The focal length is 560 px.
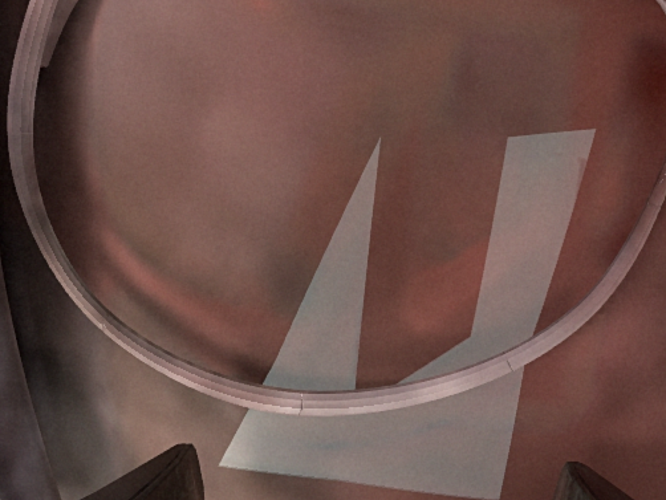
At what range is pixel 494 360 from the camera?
9.1cm

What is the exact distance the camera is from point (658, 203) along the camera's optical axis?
8.0 centimetres

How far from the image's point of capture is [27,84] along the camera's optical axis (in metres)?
0.082

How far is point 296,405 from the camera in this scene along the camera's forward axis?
0.304 feet

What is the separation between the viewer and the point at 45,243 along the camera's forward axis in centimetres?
8.9

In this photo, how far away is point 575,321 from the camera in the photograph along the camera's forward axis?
8.6 cm

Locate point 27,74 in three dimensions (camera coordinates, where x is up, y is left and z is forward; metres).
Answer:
(0.029, 0.051, 0.081)

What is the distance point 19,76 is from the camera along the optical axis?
81 mm

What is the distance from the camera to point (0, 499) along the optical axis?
90 mm

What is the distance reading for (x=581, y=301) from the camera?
3.40 inches
